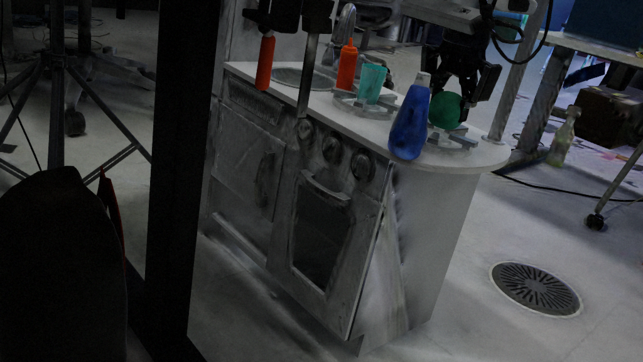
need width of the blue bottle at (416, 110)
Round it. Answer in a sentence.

My estimate is 0.05 m.

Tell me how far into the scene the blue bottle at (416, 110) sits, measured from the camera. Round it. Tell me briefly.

Close to 0.77 m.

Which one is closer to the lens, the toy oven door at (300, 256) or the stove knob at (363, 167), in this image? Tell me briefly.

Looks like the stove knob.

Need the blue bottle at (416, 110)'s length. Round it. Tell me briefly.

close to 0.11 m

